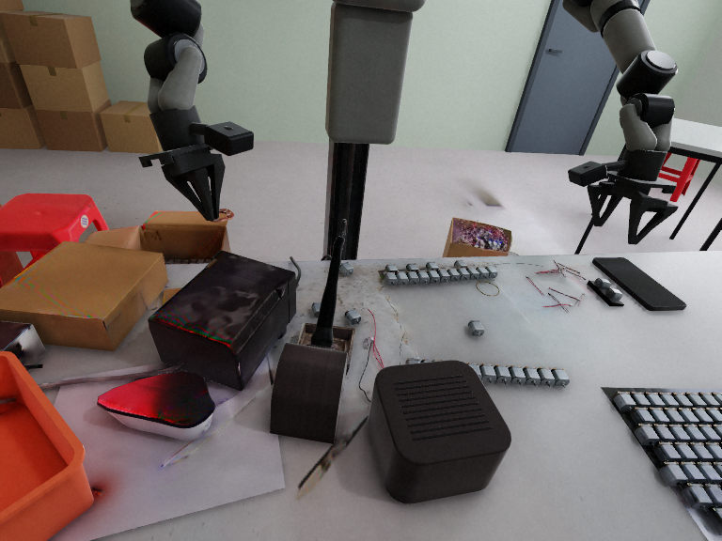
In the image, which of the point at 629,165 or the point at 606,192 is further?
the point at 606,192

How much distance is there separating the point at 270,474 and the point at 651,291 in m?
0.727

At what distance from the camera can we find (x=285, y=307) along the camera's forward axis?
515mm

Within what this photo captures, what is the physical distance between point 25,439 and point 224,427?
18.7 centimetres

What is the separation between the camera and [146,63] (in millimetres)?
477

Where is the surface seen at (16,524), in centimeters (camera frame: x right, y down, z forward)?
(-25.3, 18.7, 28.4)

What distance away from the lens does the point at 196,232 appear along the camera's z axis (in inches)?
41.76

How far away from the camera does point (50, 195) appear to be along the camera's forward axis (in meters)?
1.443

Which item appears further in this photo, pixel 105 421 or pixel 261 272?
pixel 261 272

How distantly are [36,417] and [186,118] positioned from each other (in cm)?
36.5

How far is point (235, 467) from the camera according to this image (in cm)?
38.3

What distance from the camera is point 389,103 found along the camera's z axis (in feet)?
2.954

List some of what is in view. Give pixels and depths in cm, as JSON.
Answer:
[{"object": "black soldering iron stand", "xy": [301, 404], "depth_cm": 38.5}, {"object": "small closed carton", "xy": [112, 281], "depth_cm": 51.4}, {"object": "black soldering station", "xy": [215, 322], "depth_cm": 43.3}]

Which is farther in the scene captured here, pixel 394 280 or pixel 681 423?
pixel 394 280

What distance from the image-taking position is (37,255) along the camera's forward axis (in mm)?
1580

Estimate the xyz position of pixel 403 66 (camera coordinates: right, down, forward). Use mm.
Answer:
(95, -456, 863)

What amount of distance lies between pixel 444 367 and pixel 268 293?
8.89 inches

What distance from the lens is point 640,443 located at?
45.4 centimetres
